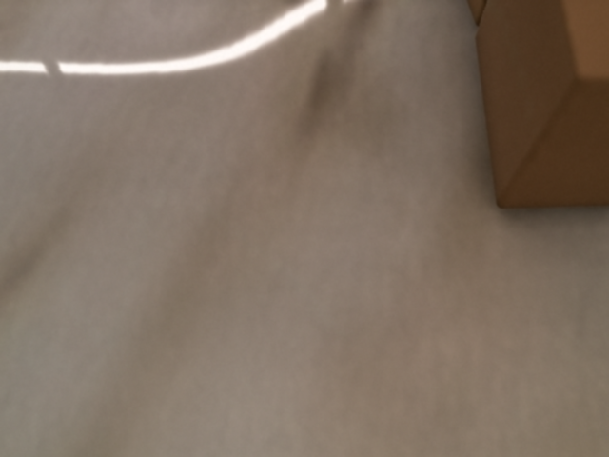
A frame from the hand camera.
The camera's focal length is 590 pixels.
depth of point (446, 395)
[A] 13.6 centimetres
[B] 27.4 centimetres
[C] 55.3 centimetres
Answer: A
Point (540, 9) further away than point (106, 177)?
[A] No
[B] Yes
Answer: A
What distance is point (521, 260) from the camera at?
[A] 15.0 centimetres
[B] 10.6 centimetres
Answer: A
how far is point (367, 453) from point (52, 343) in real life
[A] 13.5 centimetres
[B] 7.8 centimetres
[C] 23.1 centimetres
Answer: B
What's the range from the camera to point (367, 453)?
[A] 13.1 centimetres
[B] 25.2 centimetres
Answer: A
How far off is point (278, 327) from whoever took this picture?
[A] 14.3 centimetres
[B] 9.0 centimetres
Answer: A
Depth estimate for point (52, 343), please.
[A] 23.0 centimetres
[B] 8.8 centimetres
[C] 14.2 centimetres
[D] 5.4 centimetres
Answer: C
